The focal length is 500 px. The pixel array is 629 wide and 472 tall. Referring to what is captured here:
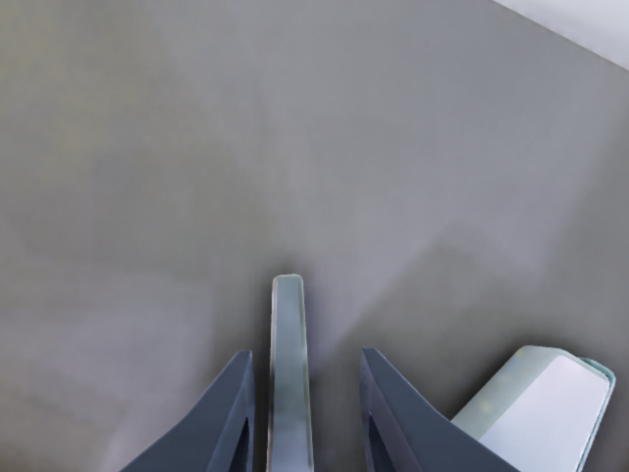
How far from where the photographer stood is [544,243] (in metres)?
0.143

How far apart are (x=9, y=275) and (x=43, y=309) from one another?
0.014m

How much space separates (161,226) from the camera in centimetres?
14.0

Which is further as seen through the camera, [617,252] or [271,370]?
[617,252]

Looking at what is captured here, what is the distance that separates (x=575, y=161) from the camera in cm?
14.7

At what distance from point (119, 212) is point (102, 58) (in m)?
0.047

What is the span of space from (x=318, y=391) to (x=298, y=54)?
3.85 inches

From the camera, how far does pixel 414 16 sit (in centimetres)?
15.3

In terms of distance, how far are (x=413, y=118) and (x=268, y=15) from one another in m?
0.054

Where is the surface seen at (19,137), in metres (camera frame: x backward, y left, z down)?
(-0.143, 0.085, -0.028)

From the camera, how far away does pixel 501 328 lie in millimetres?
138

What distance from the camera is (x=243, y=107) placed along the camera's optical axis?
14.6cm

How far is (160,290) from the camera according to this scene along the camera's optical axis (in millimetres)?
137

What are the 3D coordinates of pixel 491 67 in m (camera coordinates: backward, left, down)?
(-0.151, -0.053, -0.051)

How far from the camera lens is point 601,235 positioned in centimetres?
14.3

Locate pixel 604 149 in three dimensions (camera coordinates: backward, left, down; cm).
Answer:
(-14.8, -8.5, -2.5)

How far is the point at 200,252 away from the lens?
5.47 inches

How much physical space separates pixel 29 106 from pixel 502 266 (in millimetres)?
144

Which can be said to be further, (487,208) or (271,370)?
(487,208)

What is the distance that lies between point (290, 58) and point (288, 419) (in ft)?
0.334
